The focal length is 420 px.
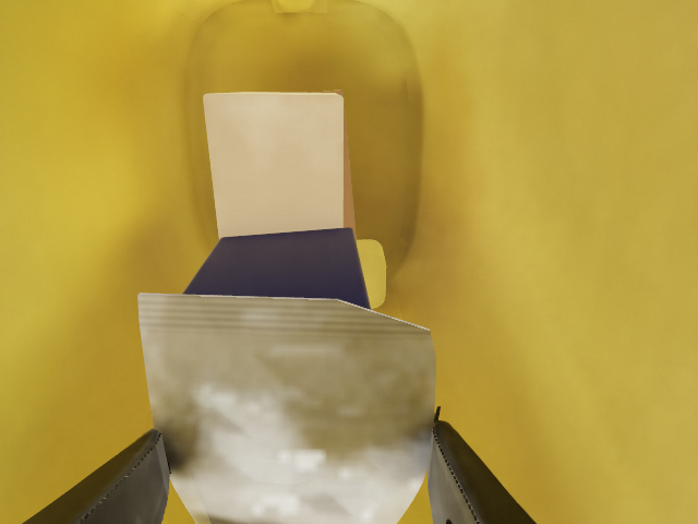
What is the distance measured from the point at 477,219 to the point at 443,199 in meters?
0.063

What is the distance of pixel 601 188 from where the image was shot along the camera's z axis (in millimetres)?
108

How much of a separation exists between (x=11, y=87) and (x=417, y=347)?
180 mm

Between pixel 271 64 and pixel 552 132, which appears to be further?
pixel 271 64

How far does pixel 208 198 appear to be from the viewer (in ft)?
1.119

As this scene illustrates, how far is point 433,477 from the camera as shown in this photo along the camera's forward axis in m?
0.089

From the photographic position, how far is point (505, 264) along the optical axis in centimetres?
17.0

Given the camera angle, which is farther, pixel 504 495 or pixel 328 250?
pixel 328 250

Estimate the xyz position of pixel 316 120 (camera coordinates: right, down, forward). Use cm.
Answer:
(-1.3, -5.8, 17.3)

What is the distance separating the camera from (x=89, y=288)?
8.12 inches

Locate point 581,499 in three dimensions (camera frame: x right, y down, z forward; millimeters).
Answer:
(65, 67, 117)

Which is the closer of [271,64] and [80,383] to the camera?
[80,383]

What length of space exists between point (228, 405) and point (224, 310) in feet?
0.069

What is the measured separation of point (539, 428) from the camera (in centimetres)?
14.1

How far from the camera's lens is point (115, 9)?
0.204 m

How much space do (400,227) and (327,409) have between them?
0.285 metres

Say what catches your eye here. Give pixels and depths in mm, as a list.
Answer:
- silvery-grey wrapper (359, 383): 82 mm
- tan box (261, 134): 174 mm

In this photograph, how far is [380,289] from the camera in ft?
1.060
